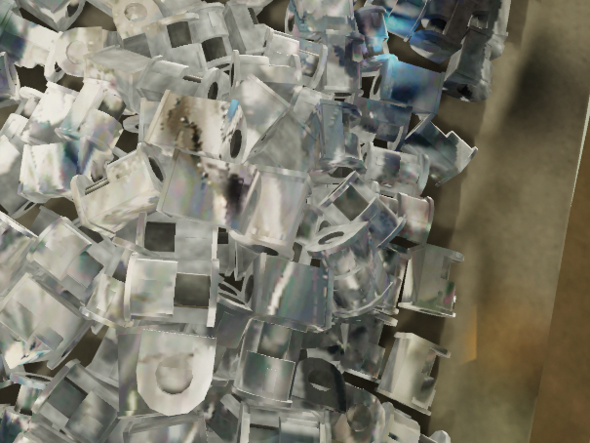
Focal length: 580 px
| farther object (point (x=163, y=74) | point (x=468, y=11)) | Point (x=468, y=11) |
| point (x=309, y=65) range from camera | 351 millimeters |
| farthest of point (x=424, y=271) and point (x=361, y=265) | Point (x=424, y=271) |
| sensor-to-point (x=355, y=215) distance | 307 millimeters |
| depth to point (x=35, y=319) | 268 millimeters |
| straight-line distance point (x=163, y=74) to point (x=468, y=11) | 206 millimeters |
